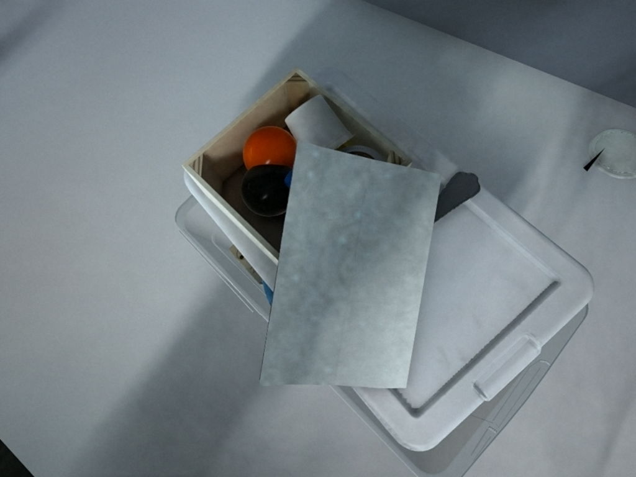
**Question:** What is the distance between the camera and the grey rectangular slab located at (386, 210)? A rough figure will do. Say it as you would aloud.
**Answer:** Twenty-eight centimetres.

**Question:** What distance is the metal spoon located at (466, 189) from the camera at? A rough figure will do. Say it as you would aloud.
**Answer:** Thirty-three centimetres.

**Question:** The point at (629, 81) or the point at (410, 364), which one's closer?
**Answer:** The point at (410, 364).

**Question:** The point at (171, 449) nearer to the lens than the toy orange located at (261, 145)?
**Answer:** No.

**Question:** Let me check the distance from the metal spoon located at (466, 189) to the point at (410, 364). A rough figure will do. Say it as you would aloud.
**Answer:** Sixteen centimetres.

